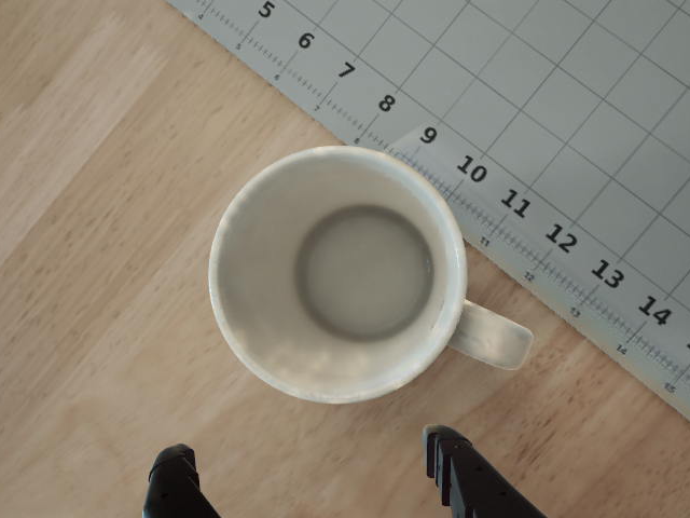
Please give distance of the point at column 97, row 286 from the white mug seen at column 331, row 311. [m] Use a full sentence.
Answer: The segment joining the point at column 97, row 286 and the white mug seen at column 331, row 311 has a length of 0.123m.
depth of the point at column 97, row 286
[m] Use a full sentence.
Answer: Looking through the camera, the point at column 97, row 286 is about 0.297m away.
distance camera the point at column 19, row 458
[m] Use a full sentence.
Answer: The point at column 19, row 458 is at a depth of 0.301m.
